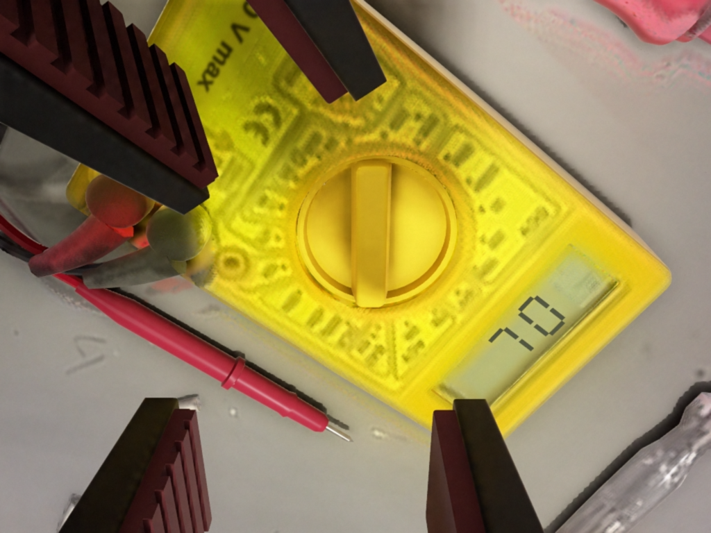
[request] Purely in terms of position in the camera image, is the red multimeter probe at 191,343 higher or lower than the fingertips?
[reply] higher
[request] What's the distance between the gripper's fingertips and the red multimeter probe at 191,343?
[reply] 87 mm
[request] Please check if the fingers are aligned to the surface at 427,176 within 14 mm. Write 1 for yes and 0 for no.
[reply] 0
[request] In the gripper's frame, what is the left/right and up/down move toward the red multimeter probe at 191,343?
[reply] left 40 mm, then down 25 mm
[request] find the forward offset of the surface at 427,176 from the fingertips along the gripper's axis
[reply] 57 mm
